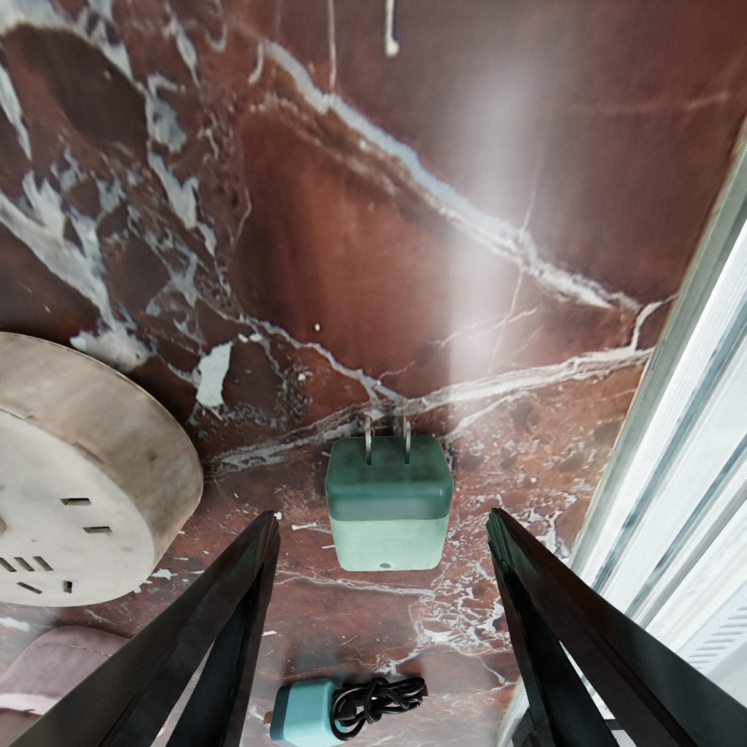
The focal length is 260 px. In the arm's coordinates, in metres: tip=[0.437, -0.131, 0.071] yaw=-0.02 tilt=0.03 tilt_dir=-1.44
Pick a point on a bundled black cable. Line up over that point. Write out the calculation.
Bundled black cable: pixel (348, 695)
Where the gripper would land: (380, 475)
Offset right in the image ≈ -0.029 m
Offset up in the image ≈ -0.211 m
Image right, in the arm's axes = (cos(yaw), sin(yaw)) = (cos(-0.02), sin(-0.02)) = (1.000, -0.020)
Image up, in the arm's axes = (-sin(yaw), cos(yaw)) = (0.020, 1.000)
Move = offset right × image right + offset up × image up = -0.029 × (1.000, -0.020) + (-0.211) × (0.020, 1.000) = (-0.033, -0.210) m
Target = tip + move = (0.437, -0.131) + (-0.033, -0.210) = (0.404, -0.341) m
Distance to move = √((-0.033)² + (-0.210)²) = 0.213 m
Lined up to begin with (within 0.02 m)? 0.213 ≥ 0.02, so no
